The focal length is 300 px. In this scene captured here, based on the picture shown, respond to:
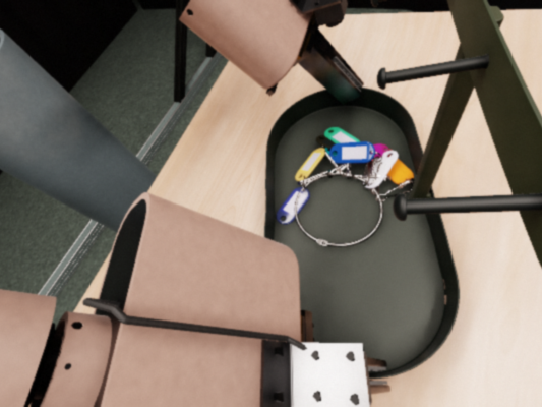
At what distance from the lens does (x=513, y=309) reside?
25.5cm

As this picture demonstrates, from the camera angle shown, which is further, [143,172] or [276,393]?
[143,172]

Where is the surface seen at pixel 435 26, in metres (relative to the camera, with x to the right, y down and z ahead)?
(0.225, -0.243, 0.423)

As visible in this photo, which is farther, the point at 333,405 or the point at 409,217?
the point at 409,217

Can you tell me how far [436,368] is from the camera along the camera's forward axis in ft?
0.814

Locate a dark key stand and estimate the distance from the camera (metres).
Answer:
(369, 298), 0.267 metres

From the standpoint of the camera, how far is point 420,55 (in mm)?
406

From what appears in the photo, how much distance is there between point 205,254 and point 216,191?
256 mm

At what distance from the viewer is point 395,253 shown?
280mm

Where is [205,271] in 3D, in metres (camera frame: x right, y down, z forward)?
(-0.030, 0.031, 0.134)

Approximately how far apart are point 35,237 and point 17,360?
1644 mm

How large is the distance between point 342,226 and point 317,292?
0.070m

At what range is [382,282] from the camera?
27.1 centimetres

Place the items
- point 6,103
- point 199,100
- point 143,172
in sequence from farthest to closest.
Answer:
point 199,100
point 143,172
point 6,103

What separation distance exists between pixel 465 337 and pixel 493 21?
0.773ft

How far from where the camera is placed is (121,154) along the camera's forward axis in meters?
0.603

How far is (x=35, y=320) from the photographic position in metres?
0.093

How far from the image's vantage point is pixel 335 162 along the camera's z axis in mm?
328
